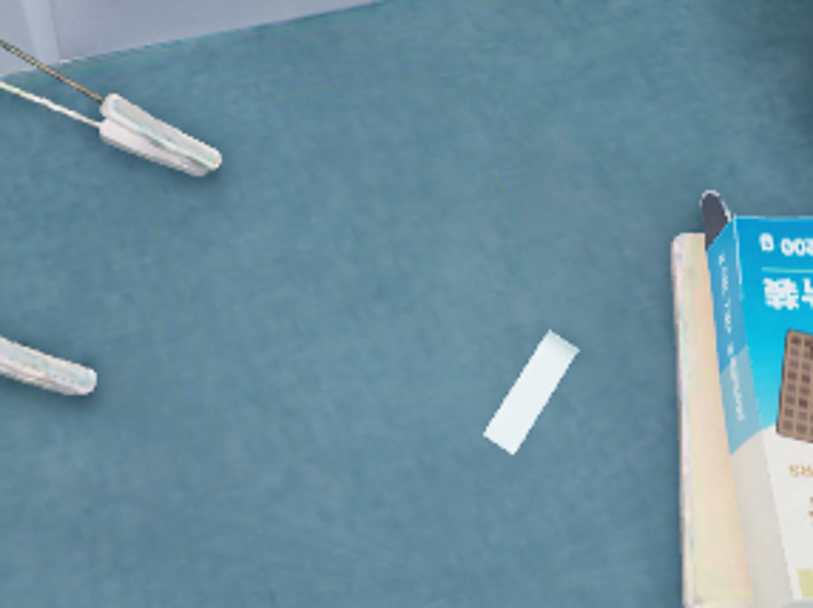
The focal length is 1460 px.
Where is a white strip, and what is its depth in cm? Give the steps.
Position in the image: (541, 379)
Opposite edges: (497, 445), (563, 341)
Size in pixels = √((563 − 497)² + (445 − 341)²) = 123 px
Actual size ≈ 7.0 cm
Depth = focal length × actual size / size in pixels = 1460 × 7.0 / 123 = 83.1 cm
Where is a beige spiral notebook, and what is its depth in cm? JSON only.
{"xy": [714, 538], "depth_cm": 76.4}
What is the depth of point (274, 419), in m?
0.766
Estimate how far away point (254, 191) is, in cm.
83.0
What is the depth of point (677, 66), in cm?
92.0
